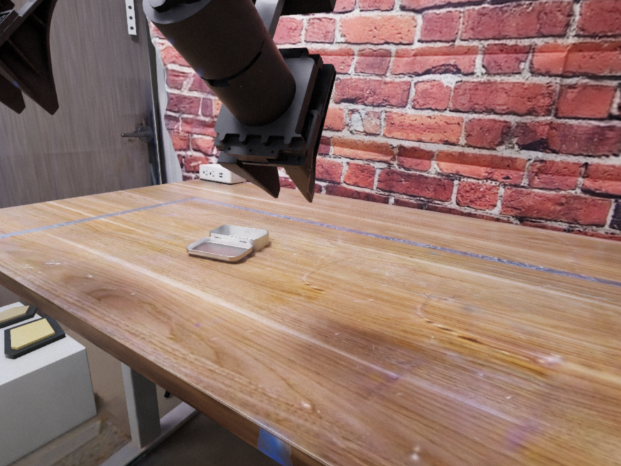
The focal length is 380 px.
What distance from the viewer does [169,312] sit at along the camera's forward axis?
42.3cm

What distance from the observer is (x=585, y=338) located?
39.9 centimetres

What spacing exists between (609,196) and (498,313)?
492 millimetres

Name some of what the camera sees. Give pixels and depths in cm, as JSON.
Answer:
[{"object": "silver hinged tin", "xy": [229, 248], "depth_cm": 61.0}]

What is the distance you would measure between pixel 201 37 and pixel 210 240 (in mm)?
446

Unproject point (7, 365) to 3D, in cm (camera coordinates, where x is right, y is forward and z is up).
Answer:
(-96.4, 121.0, -42.4)

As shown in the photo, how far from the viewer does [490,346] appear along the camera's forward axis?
0.38m

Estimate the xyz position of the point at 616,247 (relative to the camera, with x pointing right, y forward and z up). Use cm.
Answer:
(55.4, 69.2, -2.7)

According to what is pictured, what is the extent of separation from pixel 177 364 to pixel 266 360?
7.9cm

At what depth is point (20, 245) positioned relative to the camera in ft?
2.00

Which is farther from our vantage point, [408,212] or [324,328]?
[408,212]

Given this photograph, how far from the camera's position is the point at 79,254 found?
1.903ft

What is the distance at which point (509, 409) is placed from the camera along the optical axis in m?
0.30

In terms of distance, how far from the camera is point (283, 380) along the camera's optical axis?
0.32 meters

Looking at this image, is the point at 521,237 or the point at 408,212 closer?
the point at 521,237

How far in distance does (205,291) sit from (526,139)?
0.71m

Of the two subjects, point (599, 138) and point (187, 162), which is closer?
point (599, 138)

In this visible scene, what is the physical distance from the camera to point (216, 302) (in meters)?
0.45
